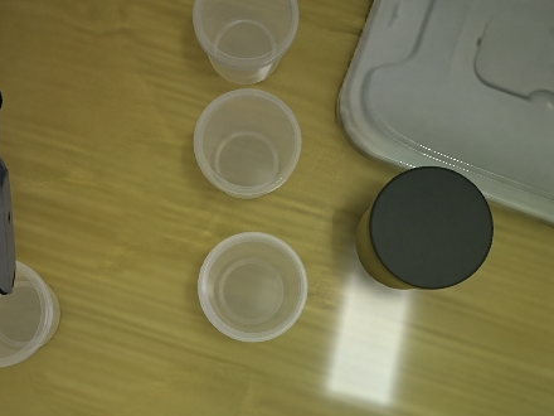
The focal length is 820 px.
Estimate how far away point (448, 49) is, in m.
0.482
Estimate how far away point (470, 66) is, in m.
0.481
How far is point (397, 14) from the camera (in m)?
0.487
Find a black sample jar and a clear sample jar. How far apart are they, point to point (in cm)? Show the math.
Black sample jar: at (447, 242), depth: about 40.9 cm
Clear sample jar: at (243, 159), depth: about 43.2 cm
Offset across the image: about 11.1 cm
Depth offset = 43.2 - 40.9 = 2.3 cm
Straight-line distance = sqrt(offset across the image^2 + depth offset^2) = sqrt(11.1^2 + 2.3^2) = 11.3 cm
